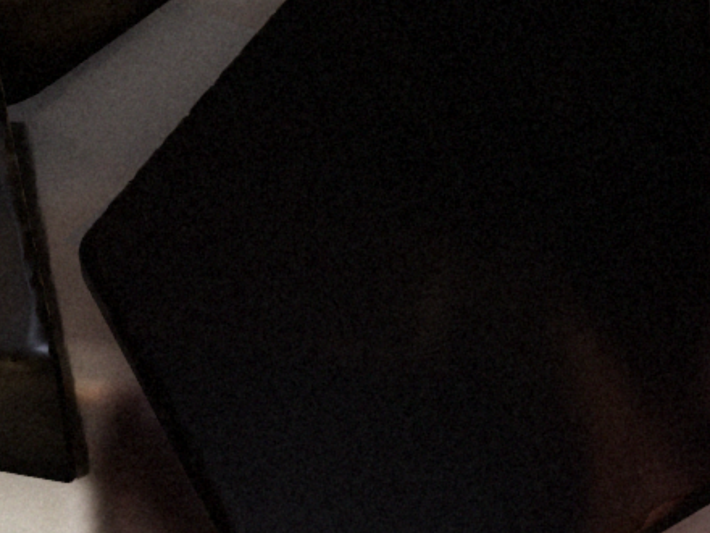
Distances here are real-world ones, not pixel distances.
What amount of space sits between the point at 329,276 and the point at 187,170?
0.069ft

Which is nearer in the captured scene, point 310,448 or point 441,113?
point 310,448

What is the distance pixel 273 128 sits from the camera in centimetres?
20.0

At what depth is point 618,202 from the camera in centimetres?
19.5

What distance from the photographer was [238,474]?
0.176 meters

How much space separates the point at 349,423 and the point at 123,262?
0.031 meters

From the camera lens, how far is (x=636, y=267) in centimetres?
19.0

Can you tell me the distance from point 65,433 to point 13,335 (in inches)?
0.45

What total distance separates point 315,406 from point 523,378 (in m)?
0.021

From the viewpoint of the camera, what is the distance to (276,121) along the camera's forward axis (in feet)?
0.659

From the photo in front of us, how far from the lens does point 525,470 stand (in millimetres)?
176

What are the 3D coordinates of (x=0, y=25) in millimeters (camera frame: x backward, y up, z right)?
(-207, 27, -40)

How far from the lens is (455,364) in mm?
183

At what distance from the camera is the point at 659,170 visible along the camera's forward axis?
19.8 cm

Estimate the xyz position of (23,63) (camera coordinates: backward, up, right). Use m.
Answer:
(-0.213, 0.024, -0.039)

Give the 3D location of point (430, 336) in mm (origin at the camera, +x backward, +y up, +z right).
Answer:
(-185, -7, 8)

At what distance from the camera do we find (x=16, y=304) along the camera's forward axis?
0.552 ft

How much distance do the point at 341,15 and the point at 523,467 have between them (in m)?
0.061

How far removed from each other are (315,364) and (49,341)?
29 mm
